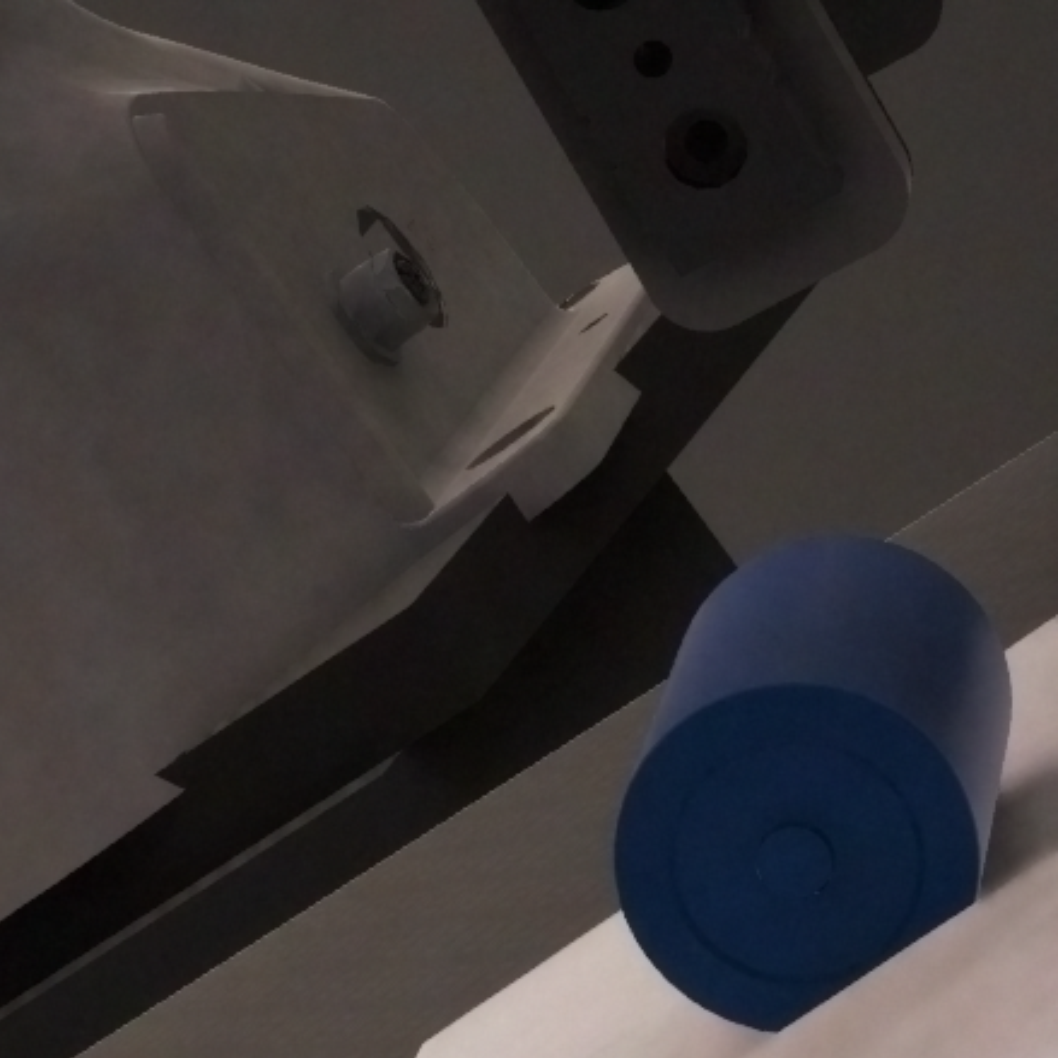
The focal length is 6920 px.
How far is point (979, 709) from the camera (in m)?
0.635
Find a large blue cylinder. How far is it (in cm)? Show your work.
Pixel: (892, 726)
Endpoints: (650, 720), (987, 849)
Span in pixels = √((987 − 650)² + (849 − 720)²) = 361 px
True span ≈ 3.3 cm
Depth = focal length × true span ÷ span in pixels = 6920 × 3.3 ÷ 361 = 63.3 cm
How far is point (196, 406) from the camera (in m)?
1.047
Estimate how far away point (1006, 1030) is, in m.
0.521
